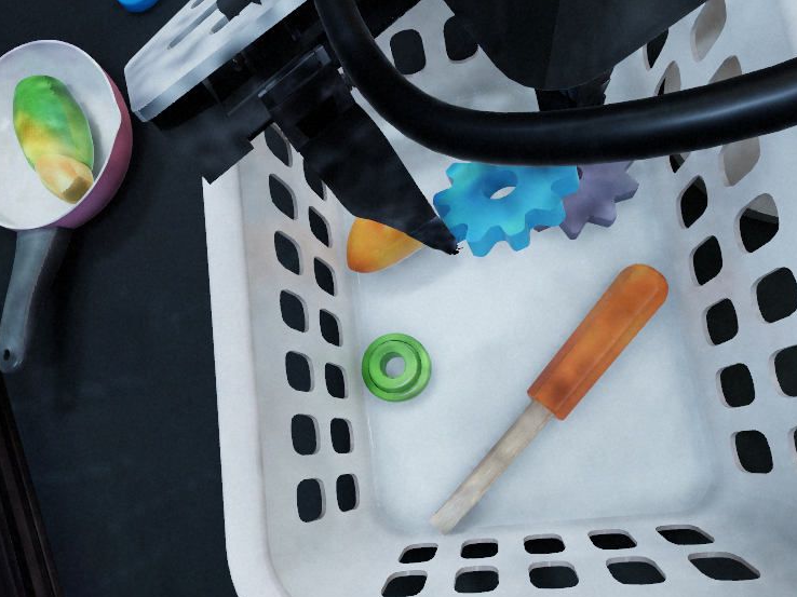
How wide is the green ring at pixel [405, 347], so I know how far to open the claw, in metres? Roughly is fine. The breadth of the green ring at pixel [405, 347] is about 0.03 m.
The long orange toy screwdriver is how far from the camera, in metres? Roughly is fine. The range from the camera to the long orange toy screwdriver is 0.24 m.
Of the green yellow food at pixel [54, 151] and the green ring at pixel [405, 347], which lies nearer to the camera? Depth-wise, of the green yellow food at pixel [54, 151] and the green ring at pixel [405, 347], the nearer is the green ring.
